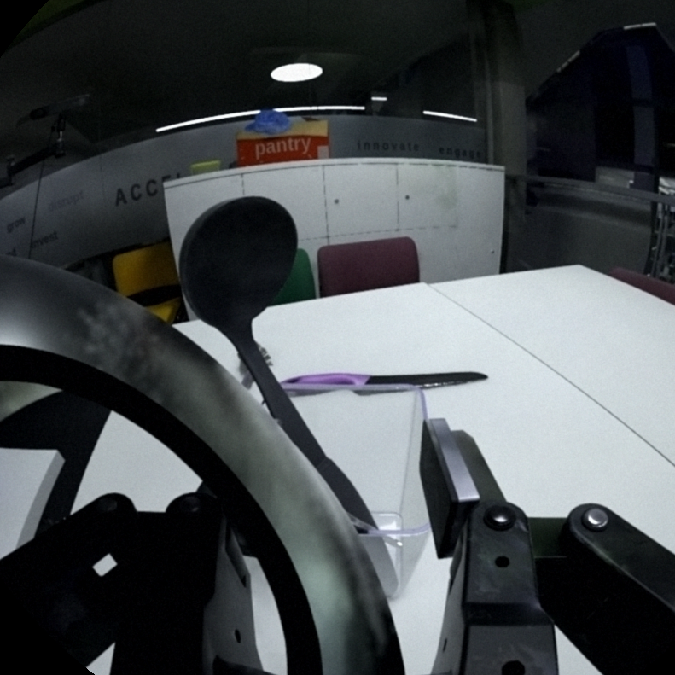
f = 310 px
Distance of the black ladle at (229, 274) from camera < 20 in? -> Yes
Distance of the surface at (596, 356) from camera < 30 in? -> Yes
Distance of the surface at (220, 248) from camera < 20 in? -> Yes
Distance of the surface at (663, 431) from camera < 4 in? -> No
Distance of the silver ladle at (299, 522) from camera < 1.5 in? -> Yes
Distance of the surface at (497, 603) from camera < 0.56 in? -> No
